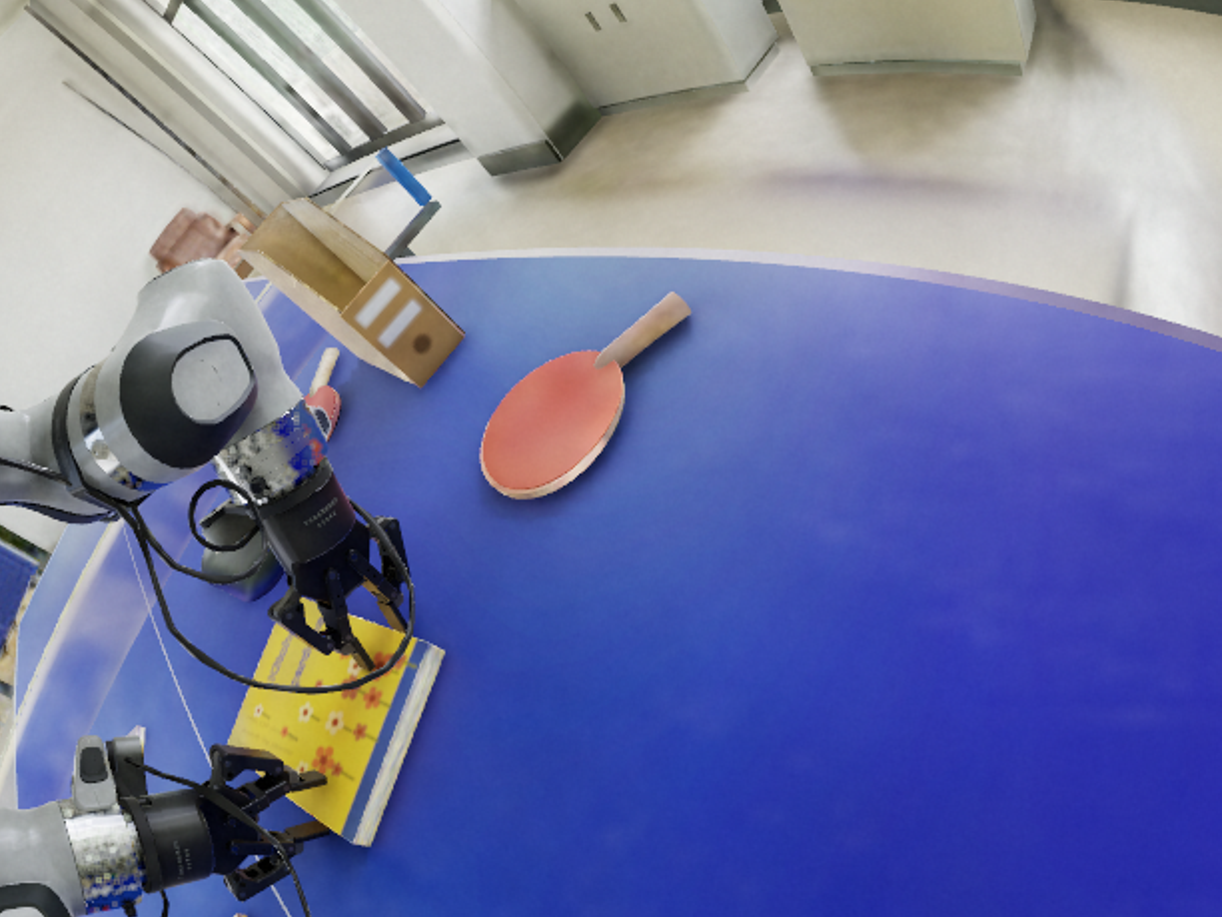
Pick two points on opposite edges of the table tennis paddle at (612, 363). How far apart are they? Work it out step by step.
True size ≈ 24.6 cm
Endpoints: (492, 485), (679, 297)
Size in pixels = √((679 - 492)² + (485 - 297)²) = 265 px
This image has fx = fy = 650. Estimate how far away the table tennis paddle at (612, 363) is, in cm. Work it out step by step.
Distance from the camera = focal length × true size / size in pixels = 650 × 24.6 / 265 = 60.3 cm
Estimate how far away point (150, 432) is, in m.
0.317
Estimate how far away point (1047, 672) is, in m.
0.282
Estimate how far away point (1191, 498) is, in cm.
25.6
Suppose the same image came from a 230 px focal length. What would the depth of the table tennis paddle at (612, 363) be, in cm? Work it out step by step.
Distance from the camera = focal length × true size / size in pixels = 230 × 24.6 / 265 = 21.4 cm
